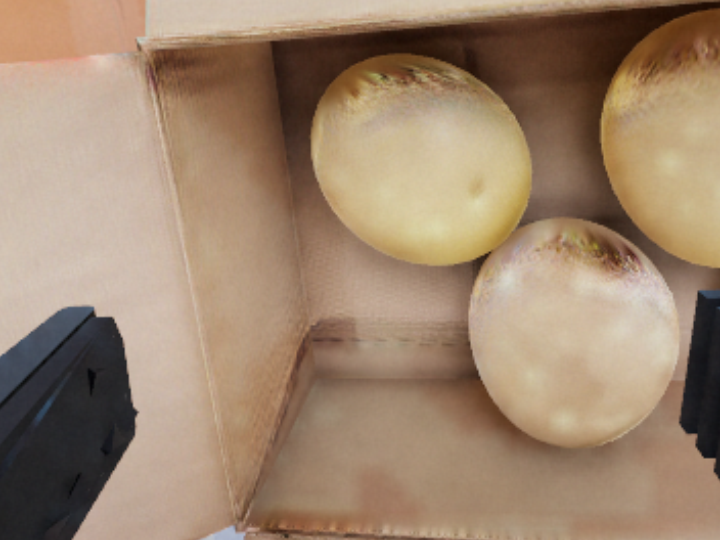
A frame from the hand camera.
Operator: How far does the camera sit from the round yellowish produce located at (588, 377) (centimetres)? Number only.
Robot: 14.6
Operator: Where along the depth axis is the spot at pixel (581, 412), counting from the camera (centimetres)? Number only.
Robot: 14.9
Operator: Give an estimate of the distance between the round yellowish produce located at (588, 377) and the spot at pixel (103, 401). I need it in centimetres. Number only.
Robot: 11.3
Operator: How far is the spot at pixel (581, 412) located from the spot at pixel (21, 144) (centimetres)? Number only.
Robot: 12.8
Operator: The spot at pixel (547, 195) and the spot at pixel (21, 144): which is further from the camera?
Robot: spot at pixel (547, 195)
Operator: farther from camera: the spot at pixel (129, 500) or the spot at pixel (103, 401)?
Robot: spot at pixel (129, 500)
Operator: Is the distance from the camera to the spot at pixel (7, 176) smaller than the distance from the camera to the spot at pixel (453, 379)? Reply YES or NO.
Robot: YES
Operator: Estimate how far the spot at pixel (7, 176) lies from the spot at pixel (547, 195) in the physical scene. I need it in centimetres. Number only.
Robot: 13.0
